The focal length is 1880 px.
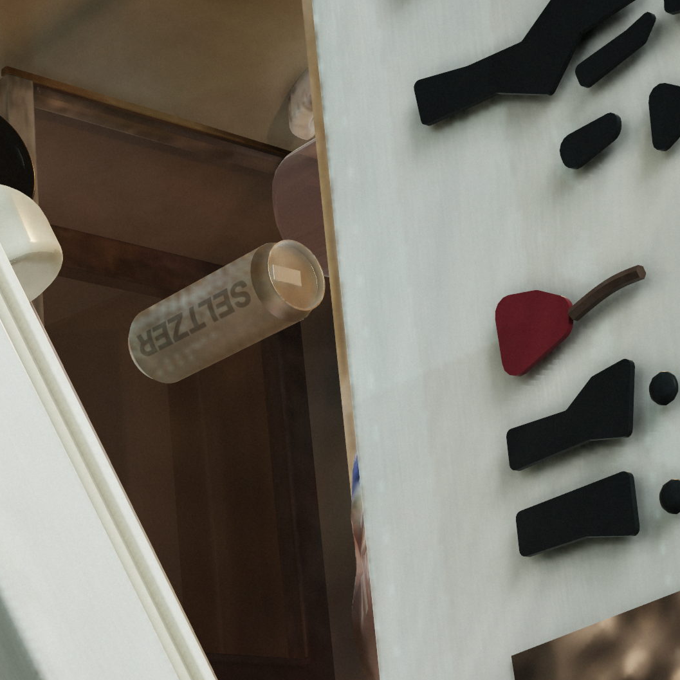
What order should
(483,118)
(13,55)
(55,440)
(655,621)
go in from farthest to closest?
(13,55) → (483,118) → (55,440) → (655,621)

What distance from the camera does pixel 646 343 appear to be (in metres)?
0.49

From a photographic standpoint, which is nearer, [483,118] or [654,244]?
[654,244]

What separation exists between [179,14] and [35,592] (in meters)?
0.75

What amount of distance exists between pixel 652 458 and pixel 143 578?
149 millimetres

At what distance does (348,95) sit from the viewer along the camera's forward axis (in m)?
0.59

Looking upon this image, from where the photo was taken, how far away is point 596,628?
48.2 cm

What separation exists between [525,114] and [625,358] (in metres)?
0.08

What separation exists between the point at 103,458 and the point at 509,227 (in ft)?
0.43

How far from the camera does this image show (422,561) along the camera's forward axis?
1.753ft

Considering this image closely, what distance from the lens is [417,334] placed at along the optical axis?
0.55m

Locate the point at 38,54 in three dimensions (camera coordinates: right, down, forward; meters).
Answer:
(-0.194, -0.184, 1.213)

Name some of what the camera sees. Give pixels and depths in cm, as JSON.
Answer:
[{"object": "magnet", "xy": [559, 44], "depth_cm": 51.9}]

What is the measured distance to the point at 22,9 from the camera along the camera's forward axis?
1161mm

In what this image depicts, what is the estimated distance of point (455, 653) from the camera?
1.703 ft

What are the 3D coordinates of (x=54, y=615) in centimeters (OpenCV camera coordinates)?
(-7.4, 7.2, 48.9)

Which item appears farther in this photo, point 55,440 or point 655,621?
point 55,440

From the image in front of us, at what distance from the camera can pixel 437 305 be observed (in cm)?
54.6
